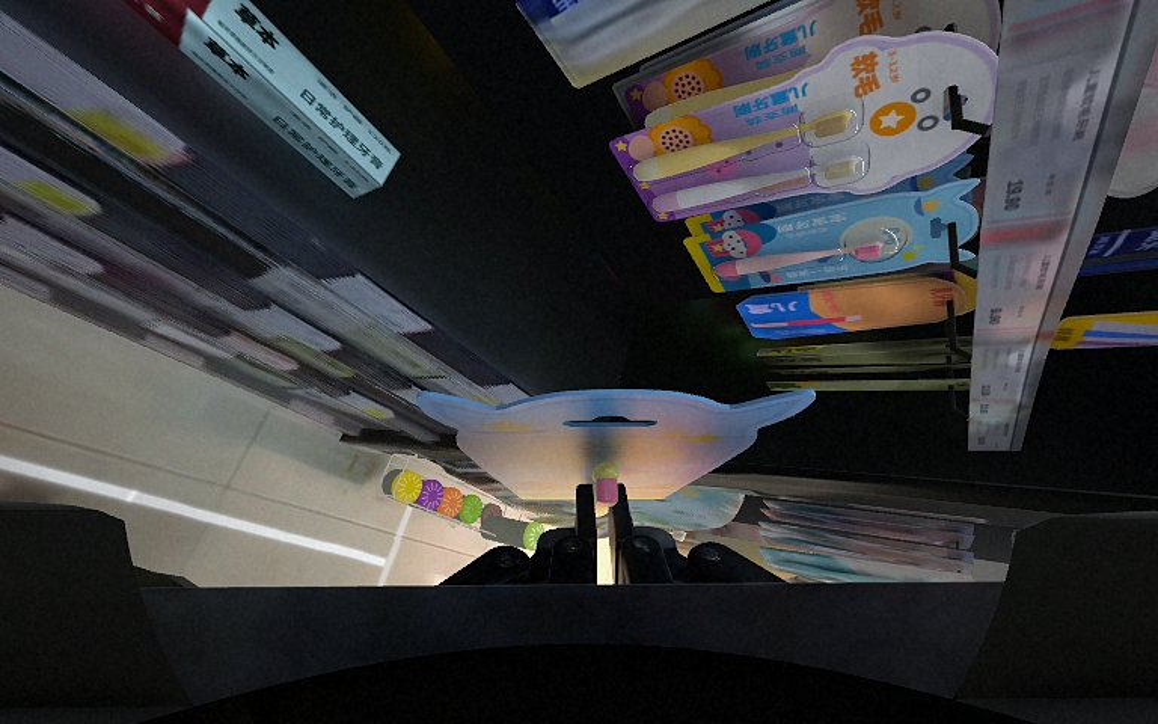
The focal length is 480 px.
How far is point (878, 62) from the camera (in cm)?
25.0
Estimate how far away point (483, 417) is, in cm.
11.2
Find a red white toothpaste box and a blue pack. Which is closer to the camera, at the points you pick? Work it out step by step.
Red white toothpaste box: pixel (210, 27), depth ≈ 32.2 cm
Blue pack: pixel (686, 424), depth ≈ 12.0 cm
Depths: 12.0 < 32.2
Answer: blue pack
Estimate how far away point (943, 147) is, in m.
0.281
